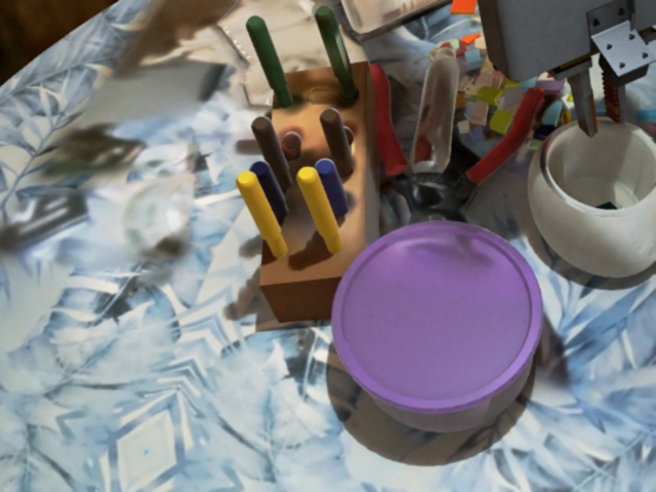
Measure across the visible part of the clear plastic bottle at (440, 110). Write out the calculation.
Physical size ≈ 2.9 cm
Edge pixels: (420, 108), (453, 112)
Size in pixels = √((453 - 420)² + (112 - 108)²) = 33 px
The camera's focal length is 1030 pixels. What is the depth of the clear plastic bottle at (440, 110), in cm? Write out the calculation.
Distance = focal length · physical size / size in pixels = 1030 · 2.9 / 33 = 90.5 cm
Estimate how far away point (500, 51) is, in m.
0.658
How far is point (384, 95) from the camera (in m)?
0.894
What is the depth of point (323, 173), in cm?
69.8
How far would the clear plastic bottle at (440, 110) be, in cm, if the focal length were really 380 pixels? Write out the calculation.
Distance = focal length · physical size / size in pixels = 380 · 2.9 / 33 = 33.4 cm
